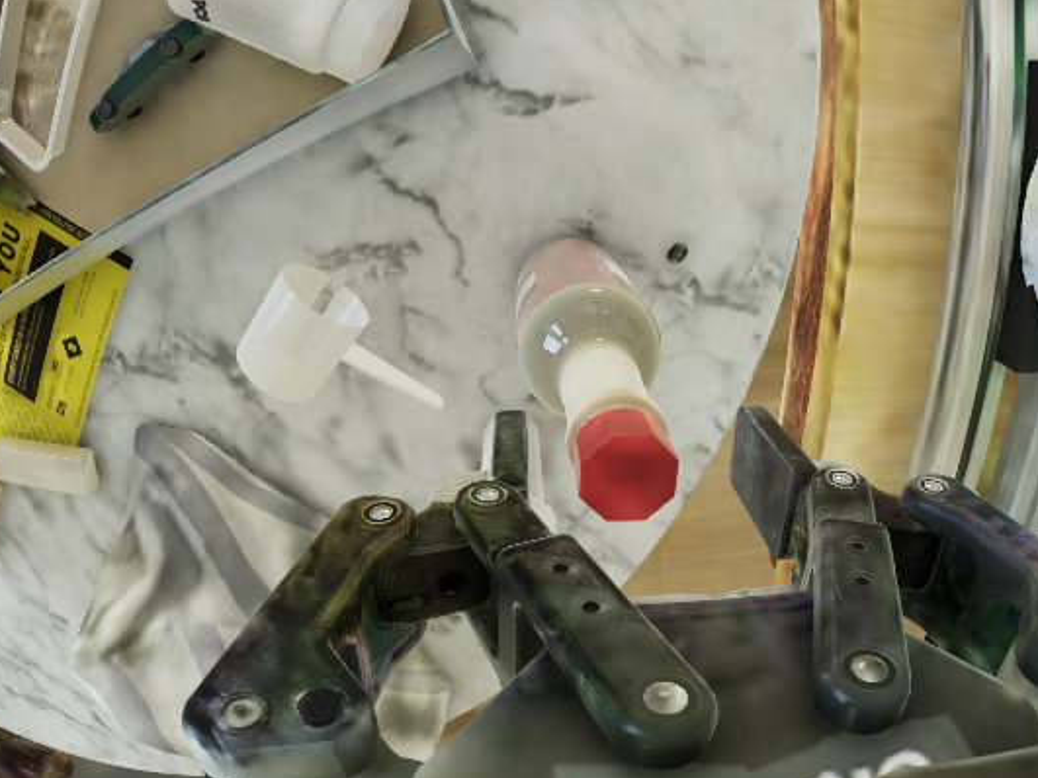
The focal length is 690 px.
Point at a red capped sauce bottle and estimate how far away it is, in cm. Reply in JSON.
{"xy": [606, 327], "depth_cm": 21.6}
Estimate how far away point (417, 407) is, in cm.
34.1
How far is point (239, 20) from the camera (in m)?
0.23
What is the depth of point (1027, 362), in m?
0.30
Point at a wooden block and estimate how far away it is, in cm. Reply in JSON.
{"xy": [73, 460], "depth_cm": 33.1}
